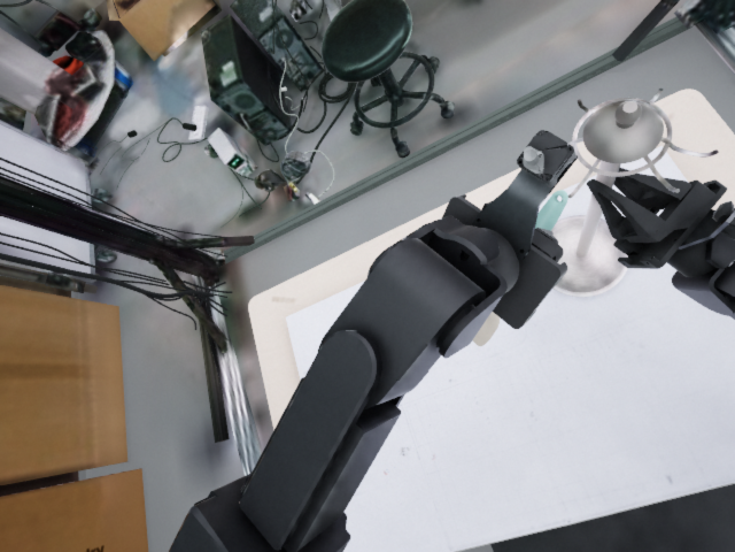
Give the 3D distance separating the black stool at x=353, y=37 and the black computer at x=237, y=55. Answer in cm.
58 cm

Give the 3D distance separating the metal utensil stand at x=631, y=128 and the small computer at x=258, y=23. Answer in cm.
172 cm

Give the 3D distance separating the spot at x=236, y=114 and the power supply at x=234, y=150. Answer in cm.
15 cm

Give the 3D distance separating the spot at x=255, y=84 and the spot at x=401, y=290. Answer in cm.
170 cm

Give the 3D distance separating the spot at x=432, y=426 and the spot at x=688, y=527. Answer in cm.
65 cm

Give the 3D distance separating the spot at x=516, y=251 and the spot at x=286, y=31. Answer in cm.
174 cm

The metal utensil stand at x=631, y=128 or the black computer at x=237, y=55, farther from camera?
the black computer

